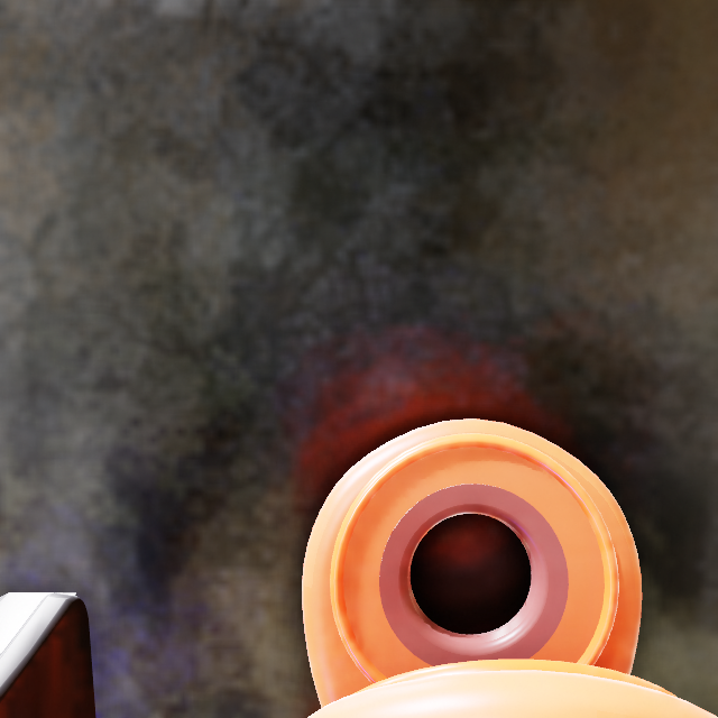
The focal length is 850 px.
please estimate depth for point 274,198
Answer:
It's 8.5 cm away.
From fingertips to point 168,49, what's the distance?
Answer:
Point 168,49 is 6.4 cm away.
Looking at the image, is point 274,198 situated on the gripper's left or right?
Answer:
Left for point 274,198.
